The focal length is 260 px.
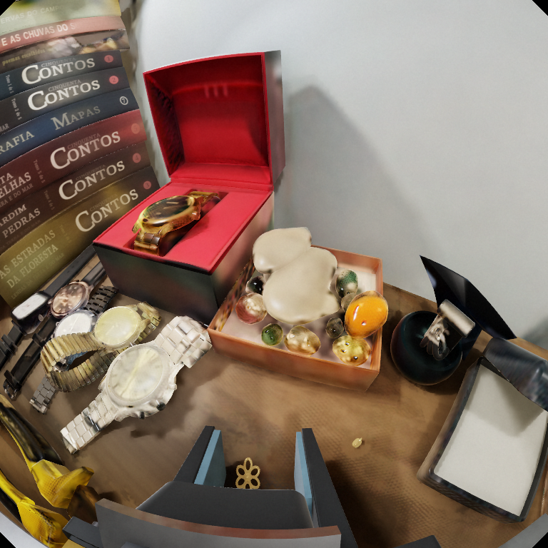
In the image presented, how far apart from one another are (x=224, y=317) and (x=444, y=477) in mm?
152

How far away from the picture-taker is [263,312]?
14.9 centimetres

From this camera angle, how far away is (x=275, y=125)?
170 mm

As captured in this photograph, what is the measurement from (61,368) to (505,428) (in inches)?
11.04

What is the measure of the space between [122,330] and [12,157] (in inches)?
7.82

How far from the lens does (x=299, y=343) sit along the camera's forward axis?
0.430ft

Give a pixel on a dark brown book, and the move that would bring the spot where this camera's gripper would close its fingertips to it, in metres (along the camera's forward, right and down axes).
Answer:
(38,207), offset (0.075, -0.218, -0.144)

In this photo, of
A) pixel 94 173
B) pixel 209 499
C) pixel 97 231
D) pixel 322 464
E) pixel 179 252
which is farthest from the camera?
pixel 97 231

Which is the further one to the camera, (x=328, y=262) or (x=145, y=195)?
(x=145, y=195)

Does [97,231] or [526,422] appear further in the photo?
[97,231]

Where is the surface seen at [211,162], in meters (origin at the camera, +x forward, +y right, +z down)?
(0.225, -0.059, -0.105)

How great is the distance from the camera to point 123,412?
0.102 meters

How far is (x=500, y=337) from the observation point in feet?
0.353

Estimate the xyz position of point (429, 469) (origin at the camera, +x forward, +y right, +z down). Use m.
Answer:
(0.080, 0.072, 0.090)

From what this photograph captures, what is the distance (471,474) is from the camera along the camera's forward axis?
0.245ft

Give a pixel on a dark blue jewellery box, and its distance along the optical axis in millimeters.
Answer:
(482, 446), 84 millimeters

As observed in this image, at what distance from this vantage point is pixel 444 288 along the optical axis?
13.7 centimetres

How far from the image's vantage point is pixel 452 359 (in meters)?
0.123

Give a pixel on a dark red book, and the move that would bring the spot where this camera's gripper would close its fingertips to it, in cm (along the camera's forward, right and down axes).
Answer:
(92, 139), offset (10.7, -18.6, -22.3)

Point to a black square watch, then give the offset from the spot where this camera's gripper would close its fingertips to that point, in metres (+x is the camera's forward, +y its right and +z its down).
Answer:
(28,315), offset (0.046, -0.193, -0.046)

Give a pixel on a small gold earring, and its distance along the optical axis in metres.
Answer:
(247, 474), 0.095 metres

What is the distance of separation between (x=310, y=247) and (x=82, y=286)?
186mm
